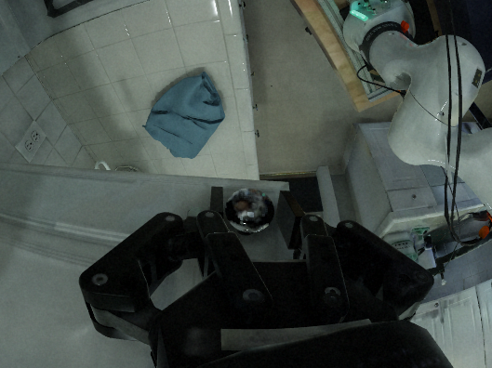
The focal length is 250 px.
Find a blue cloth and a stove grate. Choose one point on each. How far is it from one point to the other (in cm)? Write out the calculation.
Blue cloth: at (179, 106), depth ≈ 63.5 cm
Stove grate: at (81, 1), depth ≈ 46.0 cm
Gap across the image ≈ 33.4 cm
Depth gap = 63.5 - 46.0 = 17.5 cm
Total distance = sqrt(gap across the image^2 + depth gap^2) = sqrt(33.4^2 + 17.5^2) = 37.7 cm
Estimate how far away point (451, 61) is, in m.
0.225
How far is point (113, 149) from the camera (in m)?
0.874
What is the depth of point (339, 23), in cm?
53.7
